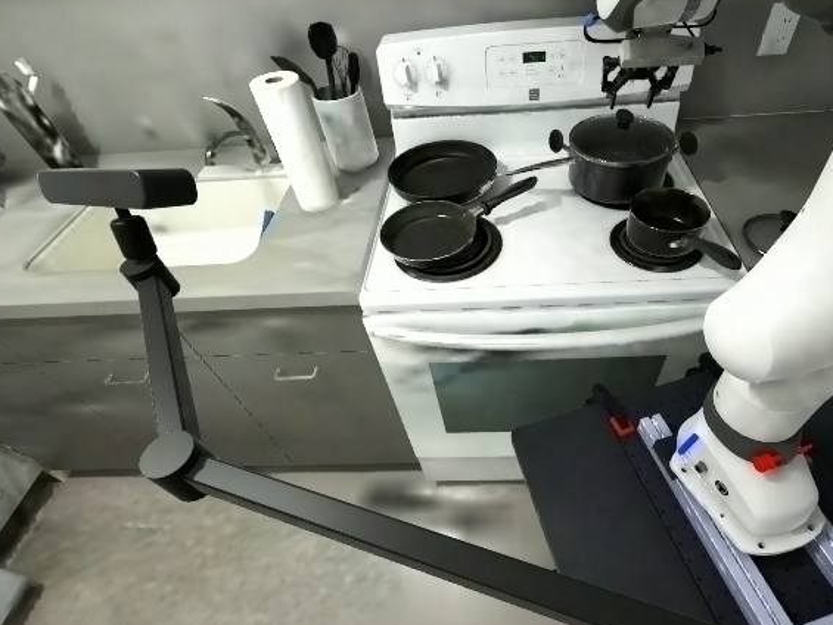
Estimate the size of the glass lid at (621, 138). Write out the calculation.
Physical span ≈ 22.9 cm
Edges: (569, 138), (676, 138)
Span in pixels = 676 - 569 = 107 px
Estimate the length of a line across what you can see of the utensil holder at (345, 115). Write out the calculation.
Physical span ≈ 11.8 cm
Edges: (324, 133), (368, 118)
Span in pixels = √((368 - 324)² + (133 - 118)²) = 46 px
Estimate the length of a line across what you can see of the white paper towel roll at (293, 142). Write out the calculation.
Physical span ≈ 9.3 cm
Edges: (277, 148), (318, 134)
Span in pixels = √((318 - 277)² + (148 - 134)²) = 43 px
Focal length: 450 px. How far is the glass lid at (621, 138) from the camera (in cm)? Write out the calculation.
Distance = focal length × physical span / span in pixels = 450 × 22.9 / 107 = 96.3 cm
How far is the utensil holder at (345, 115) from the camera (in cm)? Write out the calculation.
Distance = focal length × physical span / span in pixels = 450 × 11.8 / 46 = 115.4 cm
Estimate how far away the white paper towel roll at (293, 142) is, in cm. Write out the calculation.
Distance = focal length × physical span / span in pixels = 450 × 9.3 / 43 = 97.3 cm
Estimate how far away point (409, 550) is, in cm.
25.4
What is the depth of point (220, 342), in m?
1.04
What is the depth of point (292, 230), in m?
1.06
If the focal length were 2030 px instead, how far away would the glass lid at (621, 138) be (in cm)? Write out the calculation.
Distance = focal length × physical span / span in pixels = 2030 × 22.9 / 107 = 434.5 cm
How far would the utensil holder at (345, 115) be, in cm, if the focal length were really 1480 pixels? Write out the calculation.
Distance = focal length × physical span / span in pixels = 1480 × 11.8 / 46 = 379.7 cm
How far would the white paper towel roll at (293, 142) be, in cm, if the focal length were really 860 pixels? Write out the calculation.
Distance = focal length × physical span / span in pixels = 860 × 9.3 / 43 = 186.0 cm
